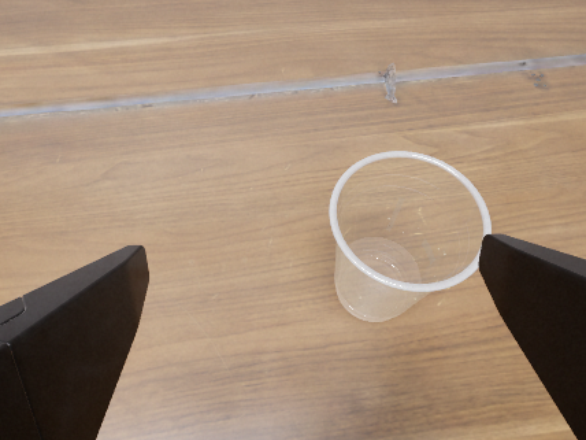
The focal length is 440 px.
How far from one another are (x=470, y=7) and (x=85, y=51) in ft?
1.542

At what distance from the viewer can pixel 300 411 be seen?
322 millimetres

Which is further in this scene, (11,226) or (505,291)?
(11,226)

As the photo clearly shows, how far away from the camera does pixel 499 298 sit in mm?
107

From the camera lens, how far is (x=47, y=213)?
39.5 cm

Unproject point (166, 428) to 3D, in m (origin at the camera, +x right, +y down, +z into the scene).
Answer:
(-0.092, 0.150, 0.313)

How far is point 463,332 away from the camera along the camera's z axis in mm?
355

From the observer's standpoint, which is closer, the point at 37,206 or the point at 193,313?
the point at 193,313

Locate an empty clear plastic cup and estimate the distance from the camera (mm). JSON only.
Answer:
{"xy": [397, 247], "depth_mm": 364}

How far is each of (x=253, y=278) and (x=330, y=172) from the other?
132 millimetres

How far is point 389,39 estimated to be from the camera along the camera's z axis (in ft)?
1.718

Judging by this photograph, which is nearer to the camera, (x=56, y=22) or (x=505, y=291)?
(x=505, y=291)

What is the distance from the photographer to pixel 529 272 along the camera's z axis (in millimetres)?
96

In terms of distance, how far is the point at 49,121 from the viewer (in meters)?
0.448

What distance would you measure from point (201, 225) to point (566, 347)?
33.6cm

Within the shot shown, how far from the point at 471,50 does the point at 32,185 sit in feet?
1.630

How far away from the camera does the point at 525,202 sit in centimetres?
41.7

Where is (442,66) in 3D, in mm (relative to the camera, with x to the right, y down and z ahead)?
(169, -174, 503)
